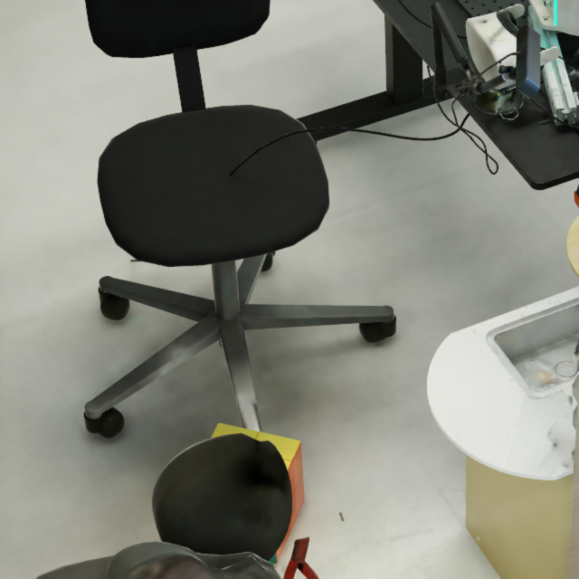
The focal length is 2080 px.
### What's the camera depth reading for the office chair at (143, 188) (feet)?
13.7 ft.

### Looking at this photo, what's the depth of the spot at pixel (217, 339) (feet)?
14.4 ft.

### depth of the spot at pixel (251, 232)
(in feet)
13.4 ft.

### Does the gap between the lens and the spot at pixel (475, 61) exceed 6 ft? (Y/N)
Y.

